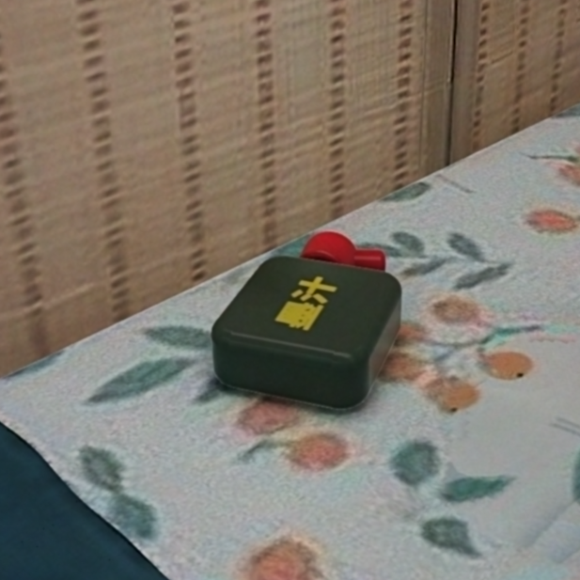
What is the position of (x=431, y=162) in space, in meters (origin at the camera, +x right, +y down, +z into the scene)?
(0.120, -0.109, 0.984)

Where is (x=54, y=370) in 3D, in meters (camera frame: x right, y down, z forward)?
(-0.102, 0.035, 0.502)

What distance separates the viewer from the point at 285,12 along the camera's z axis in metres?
0.83

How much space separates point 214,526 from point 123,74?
425mm

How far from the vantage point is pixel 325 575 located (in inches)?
15.71

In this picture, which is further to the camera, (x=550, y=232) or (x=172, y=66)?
(x=172, y=66)

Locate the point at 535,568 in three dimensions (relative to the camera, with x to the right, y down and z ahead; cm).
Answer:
(8.4, 9.6, 39.9)

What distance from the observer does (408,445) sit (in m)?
0.46

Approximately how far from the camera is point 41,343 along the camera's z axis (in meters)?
0.82

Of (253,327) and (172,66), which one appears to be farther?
(172,66)

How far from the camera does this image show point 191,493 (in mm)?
435

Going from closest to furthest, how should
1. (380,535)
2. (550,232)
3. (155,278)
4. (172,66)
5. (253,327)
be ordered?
(380,535)
(253,327)
(550,232)
(172,66)
(155,278)

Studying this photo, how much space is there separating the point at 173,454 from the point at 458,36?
584 millimetres

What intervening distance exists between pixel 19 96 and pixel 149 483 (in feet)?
1.21

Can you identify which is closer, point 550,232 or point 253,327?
point 253,327

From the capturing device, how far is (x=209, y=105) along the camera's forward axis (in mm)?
822

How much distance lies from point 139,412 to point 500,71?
2.095ft

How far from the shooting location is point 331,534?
0.41 metres

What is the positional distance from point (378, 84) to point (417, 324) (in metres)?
0.43

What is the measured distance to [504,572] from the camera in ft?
1.30

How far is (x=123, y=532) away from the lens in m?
0.42

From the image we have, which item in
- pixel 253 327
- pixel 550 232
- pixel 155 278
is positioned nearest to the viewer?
pixel 253 327

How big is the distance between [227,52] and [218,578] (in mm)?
491
